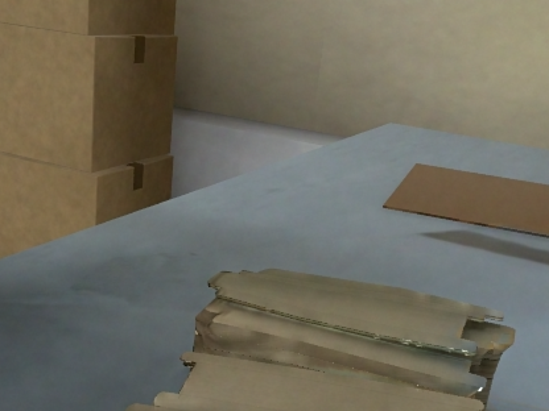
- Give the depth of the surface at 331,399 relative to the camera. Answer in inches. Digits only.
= 11.3
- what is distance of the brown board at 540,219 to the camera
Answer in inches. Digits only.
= 37.0
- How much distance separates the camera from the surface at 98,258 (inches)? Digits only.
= 25.4
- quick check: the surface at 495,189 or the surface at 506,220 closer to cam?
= surface at 506,220
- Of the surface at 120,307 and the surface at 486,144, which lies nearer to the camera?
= surface at 120,307
